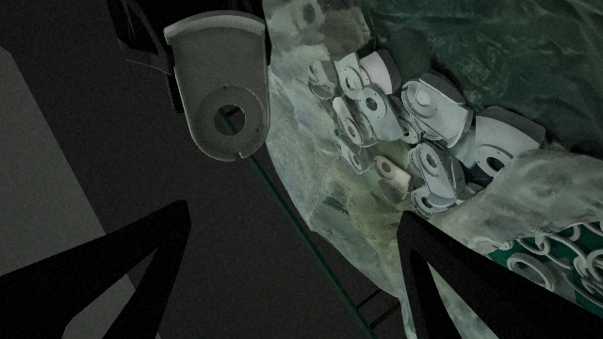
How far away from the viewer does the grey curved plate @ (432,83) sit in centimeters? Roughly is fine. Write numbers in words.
thirty-one centimetres
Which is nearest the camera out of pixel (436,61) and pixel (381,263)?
pixel (436,61)
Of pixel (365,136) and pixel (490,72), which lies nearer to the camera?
pixel (490,72)
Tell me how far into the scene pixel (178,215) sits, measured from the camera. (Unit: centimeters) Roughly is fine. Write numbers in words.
eleven centimetres
